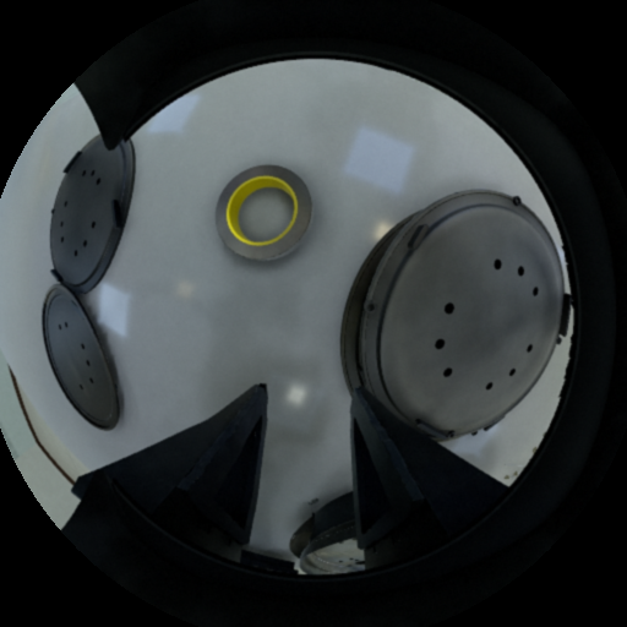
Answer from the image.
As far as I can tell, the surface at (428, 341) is 0.14 m from the camera.
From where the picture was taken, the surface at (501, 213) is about 0.11 m away.
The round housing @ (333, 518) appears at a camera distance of 0.17 m.
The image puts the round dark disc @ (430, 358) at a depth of 0.14 m.
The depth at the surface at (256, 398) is 0.08 m.
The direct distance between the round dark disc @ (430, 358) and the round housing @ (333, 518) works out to 0.19 m.
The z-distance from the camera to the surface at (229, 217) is 0.14 m.
